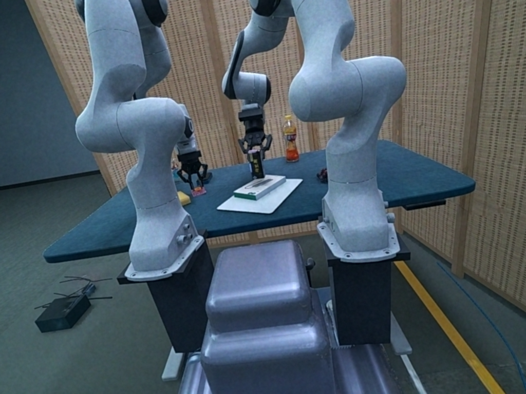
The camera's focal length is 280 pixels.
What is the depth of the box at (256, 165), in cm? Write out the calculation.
Real size ~ 11.0 cm
Edge pixels: (254, 150), (259, 178)
Size in pixels = sqrt((259 - 254)**2 + (178 - 150)**2) = 28 px
Depth = focal length * real size / size in pixels = 280 * 11.0 / 28 = 110.0 cm
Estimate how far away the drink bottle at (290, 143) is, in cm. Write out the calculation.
Real size ~ 19.8 cm
Edge pixels: (288, 120), (292, 161)
Size in pixels = sqrt((292 - 288)**2 + (161 - 120)**2) = 41 px
Depth = focal length * real size / size in pixels = 280 * 19.8 / 41 = 135.2 cm
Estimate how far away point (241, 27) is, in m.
1.550
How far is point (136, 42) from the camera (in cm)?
63.4
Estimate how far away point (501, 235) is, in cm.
121.4
